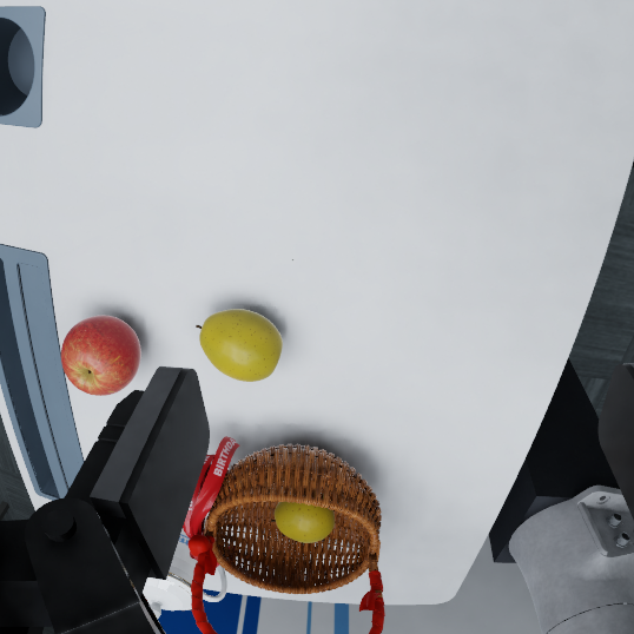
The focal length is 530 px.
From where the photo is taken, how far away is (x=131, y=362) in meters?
0.441

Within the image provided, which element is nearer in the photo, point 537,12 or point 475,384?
point 537,12

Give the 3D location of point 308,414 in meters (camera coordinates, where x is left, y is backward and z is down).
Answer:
(0.009, -0.508, 0.093)

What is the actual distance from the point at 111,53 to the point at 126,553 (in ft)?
1.266

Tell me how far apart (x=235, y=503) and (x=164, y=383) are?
0.382 meters

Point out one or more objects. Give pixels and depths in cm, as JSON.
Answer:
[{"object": "brown wicker basket", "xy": [270, 475], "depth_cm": 45.1}, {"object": "red apple", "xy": [103, 356], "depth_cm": 42.2}, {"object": "yellow green pear", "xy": [257, 350], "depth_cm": 41.4}]

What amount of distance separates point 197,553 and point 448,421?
0.267 metres

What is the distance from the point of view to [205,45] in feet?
1.132

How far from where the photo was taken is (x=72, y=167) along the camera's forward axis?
0.406m

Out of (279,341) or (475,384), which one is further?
(475,384)

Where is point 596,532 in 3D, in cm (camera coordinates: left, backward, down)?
(-29.4, -50.1, 24.9)

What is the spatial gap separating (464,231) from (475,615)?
0.935 metres

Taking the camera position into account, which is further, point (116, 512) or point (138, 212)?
point (138, 212)

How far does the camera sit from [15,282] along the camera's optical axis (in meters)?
0.471

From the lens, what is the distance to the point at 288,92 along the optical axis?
0.357m

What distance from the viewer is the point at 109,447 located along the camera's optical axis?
0.292ft

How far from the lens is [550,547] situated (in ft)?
1.727

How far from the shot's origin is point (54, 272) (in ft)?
1.514
